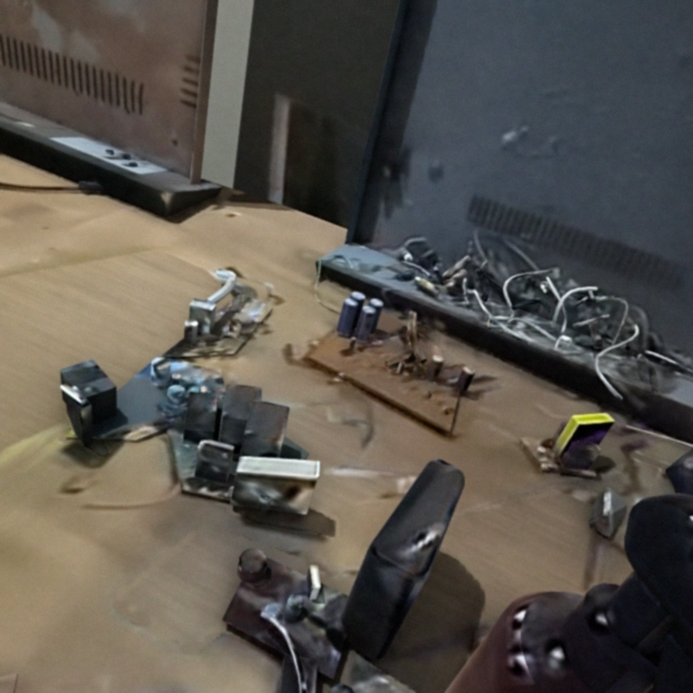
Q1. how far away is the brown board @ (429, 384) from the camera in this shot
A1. about 494 mm

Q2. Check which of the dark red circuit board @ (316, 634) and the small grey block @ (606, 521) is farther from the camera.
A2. the small grey block

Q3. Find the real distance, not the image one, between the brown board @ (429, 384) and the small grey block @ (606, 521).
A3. about 171 mm

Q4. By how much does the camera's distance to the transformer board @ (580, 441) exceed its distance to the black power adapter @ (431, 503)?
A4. about 155 mm

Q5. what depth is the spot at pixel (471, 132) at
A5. about 585 mm

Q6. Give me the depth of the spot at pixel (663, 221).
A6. about 543 mm

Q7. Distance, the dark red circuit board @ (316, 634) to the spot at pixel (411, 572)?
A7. about 76 mm

